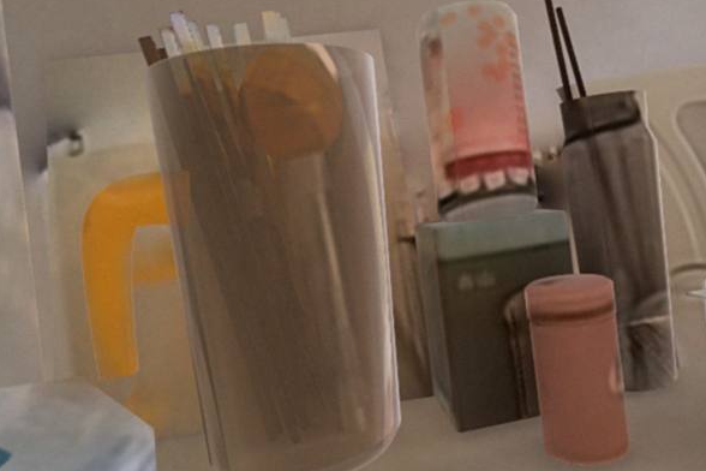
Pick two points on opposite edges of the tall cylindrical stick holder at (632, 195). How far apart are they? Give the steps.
Physical size ≈ 18.2 cm
Edges: (601, 93), (639, 391)
Size in pixels = sqrt((639 - 601)^2 + (391 - 93)^2) = 300 px
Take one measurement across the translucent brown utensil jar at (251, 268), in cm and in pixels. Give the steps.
Physical size ≈ 15.5 cm
Edges: (83, 281), (388, 258)
Size in pixels = sqrt((388 - 83)^2 + (281 - 258)^2) = 306 px
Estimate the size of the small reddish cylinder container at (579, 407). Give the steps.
Physical size ≈ 6.6 cm
Edges: (573, 325), (589, 465)
Size in pixels = sqrt((589 - 573)^2 + (465 - 325)^2) = 141 px
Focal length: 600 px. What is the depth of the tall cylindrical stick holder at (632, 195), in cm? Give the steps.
Depth = focal length * physical size / size in pixels = 600 * 18.2 / 300 = 36.4 cm
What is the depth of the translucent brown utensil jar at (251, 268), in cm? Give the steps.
Depth = focal length * physical size / size in pixels = 600 * 15.5 / 306 = 30.4 cm
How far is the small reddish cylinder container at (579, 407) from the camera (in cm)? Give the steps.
Depth = focal length * physical size / size in pixels = 600 * 6.6 / 141 = 28.1 cm
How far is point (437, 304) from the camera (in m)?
0.342
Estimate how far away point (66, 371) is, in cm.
39.9
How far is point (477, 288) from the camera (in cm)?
33.6
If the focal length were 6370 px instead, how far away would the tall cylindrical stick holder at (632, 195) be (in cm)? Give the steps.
Depth = focal length * physical size / size in pixels = 6370 * 18.2 / 300 = 386.4 cm
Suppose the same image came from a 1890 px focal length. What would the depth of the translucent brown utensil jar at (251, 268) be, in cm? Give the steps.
Depth = focal length * physical size / size in pixels = 1890 * 15.5 / 306 = 95.7 cm
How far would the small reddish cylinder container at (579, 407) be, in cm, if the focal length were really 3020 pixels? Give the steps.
Depth = focal length * physical size / size in pixels = 3020 * 6.6 / 141 = 141.4 cm
